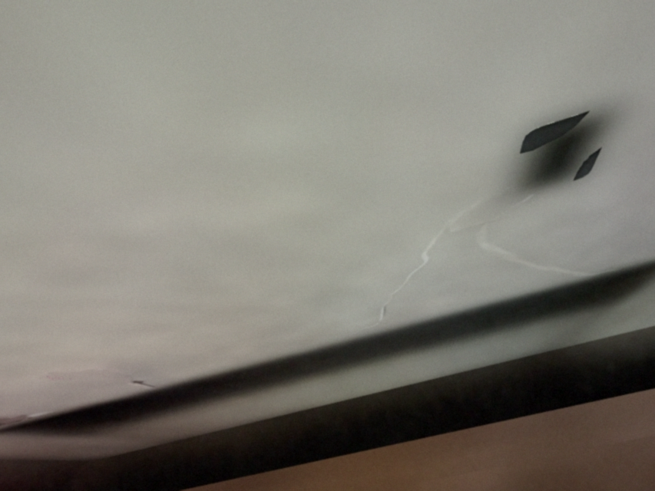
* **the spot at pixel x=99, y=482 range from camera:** 1.65 meters
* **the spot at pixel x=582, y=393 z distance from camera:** 1.48 meters
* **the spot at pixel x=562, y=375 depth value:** 1.51 meters
